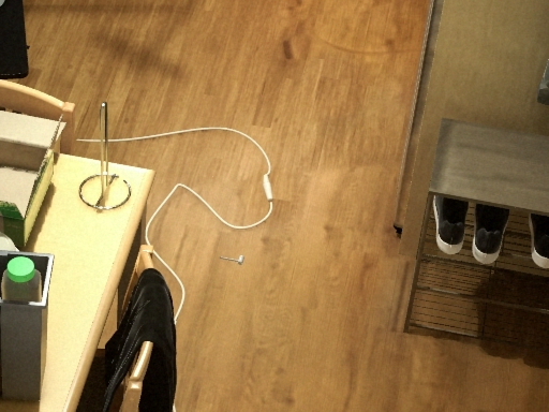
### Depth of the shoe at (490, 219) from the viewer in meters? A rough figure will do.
4.9 m, roughly.

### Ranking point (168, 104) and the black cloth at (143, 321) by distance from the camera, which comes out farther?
Point (168, 104), by depth.

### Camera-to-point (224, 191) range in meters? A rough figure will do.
About 5.6 m.

